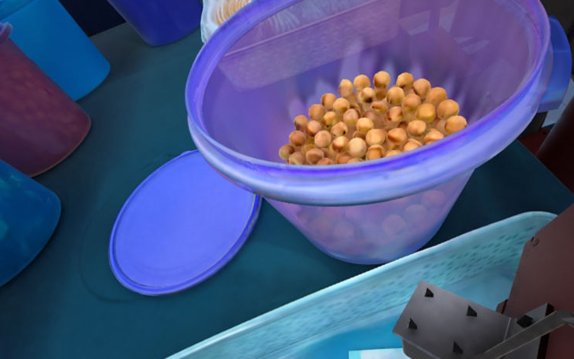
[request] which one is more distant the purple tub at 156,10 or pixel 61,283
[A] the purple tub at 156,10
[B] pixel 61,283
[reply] [A]
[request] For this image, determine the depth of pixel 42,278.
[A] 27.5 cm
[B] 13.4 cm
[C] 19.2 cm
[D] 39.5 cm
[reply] [D]
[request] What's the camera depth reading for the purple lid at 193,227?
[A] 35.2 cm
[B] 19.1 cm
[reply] [A]
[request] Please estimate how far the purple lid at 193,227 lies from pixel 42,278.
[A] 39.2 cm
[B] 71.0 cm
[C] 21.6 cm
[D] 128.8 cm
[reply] [C]
